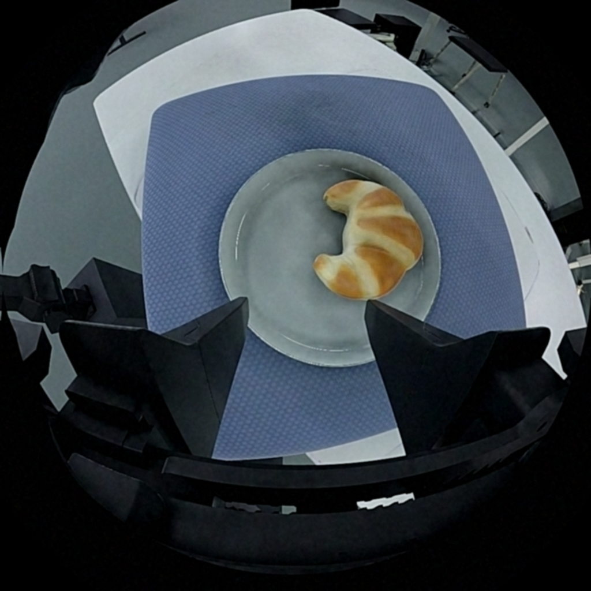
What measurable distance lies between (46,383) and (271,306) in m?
1.874

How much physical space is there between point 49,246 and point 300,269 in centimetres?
188.2

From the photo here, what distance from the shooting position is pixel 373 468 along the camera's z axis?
2.8cm

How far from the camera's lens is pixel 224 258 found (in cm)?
18.1

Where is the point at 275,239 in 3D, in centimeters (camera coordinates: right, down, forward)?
(-1.7, -4.6, 19.8)

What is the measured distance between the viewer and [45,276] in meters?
0.229

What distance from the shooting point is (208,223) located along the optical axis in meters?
0.201

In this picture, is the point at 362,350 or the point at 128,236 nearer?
the point at 362,350

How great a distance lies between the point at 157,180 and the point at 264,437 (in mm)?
273

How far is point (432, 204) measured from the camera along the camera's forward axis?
0.690 ft

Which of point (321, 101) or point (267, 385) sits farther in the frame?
point (321, 101)

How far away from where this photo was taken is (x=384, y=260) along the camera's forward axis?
0.541 feet

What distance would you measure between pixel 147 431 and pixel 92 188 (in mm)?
1781

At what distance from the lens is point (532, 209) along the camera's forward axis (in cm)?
28.4

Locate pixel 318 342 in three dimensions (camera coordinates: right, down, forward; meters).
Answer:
(0.018, 0.037, 0.191)

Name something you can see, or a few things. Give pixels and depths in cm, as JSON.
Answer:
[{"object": "bread", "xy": [367, 260], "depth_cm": 16.6}]

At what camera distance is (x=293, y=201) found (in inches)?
7.94
